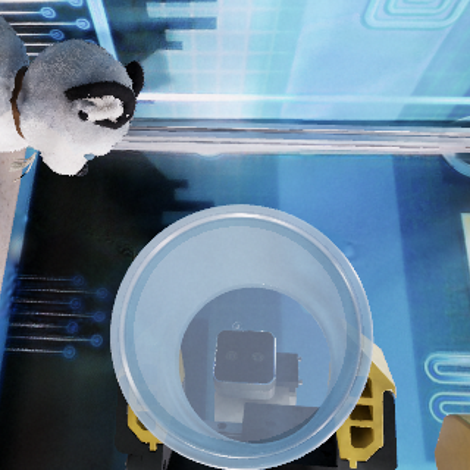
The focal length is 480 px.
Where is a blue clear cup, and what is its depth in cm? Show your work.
Pixel: (235, 322)
Edge pixels: (110, 337), (373, 337)
Apparent span = 373 - 110 = 263 px
Actual span ≈ 6.4 cm
Depth = focal length * actual span / apparent span = 480 * 6.4 / 263 = 11.7 cm
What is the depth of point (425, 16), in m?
0.588
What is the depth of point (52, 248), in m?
0.766
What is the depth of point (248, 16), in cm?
59.3
